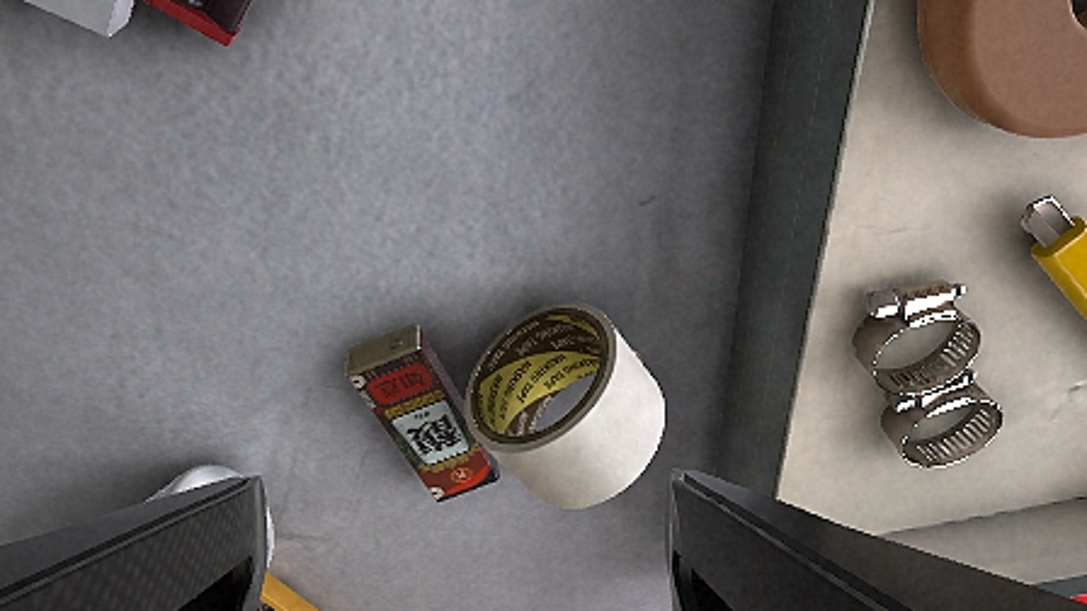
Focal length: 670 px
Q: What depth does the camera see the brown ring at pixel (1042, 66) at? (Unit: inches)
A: From the viewpoint of this photo, the brown ring at pixel (1042, 66) is 6.4 in away.
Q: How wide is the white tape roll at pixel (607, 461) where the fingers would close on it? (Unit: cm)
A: To grasp the white tape roll at pixel (607, 461), the gripper must open about 5.7 cm.
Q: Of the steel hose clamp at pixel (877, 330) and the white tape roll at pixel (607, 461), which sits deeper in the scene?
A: Checking the steel hose clamp at pixel (877, 330) against the white tape roll at pixel (607, 461), the farther from the camera turns out to be the steel hose clamp.
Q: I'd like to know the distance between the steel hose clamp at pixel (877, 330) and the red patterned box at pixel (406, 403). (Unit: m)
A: The actual distance between the steel hose clamp at pixel (877, 330) and the red patterned box at pixel (406, 403) is close to 0.151 m.
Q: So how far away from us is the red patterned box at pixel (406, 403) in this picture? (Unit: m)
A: From the viewpoint of this photo, the red patterned box at pixel (406, 403) is 0.206 m away.
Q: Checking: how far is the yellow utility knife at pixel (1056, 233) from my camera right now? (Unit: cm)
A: The camera sees the yellow utility knife at pixel (1056, 233) at a depth of 20.0 cm.
